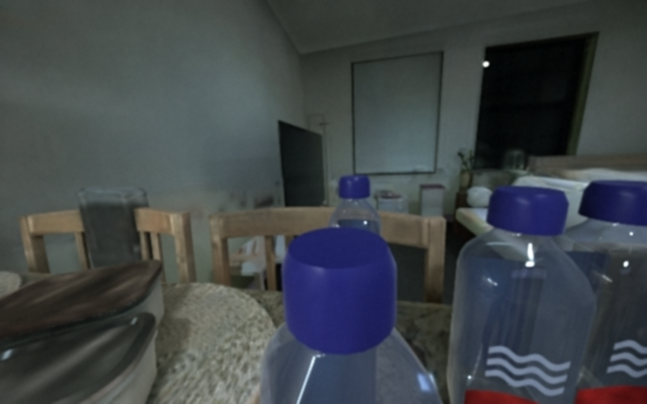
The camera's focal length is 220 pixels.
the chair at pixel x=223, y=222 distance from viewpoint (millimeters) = 468
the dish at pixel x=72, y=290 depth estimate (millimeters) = 233
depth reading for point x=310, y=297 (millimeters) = 55
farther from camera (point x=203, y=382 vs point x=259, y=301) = point x=259, y=301
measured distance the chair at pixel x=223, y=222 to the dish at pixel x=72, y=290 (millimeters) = 246
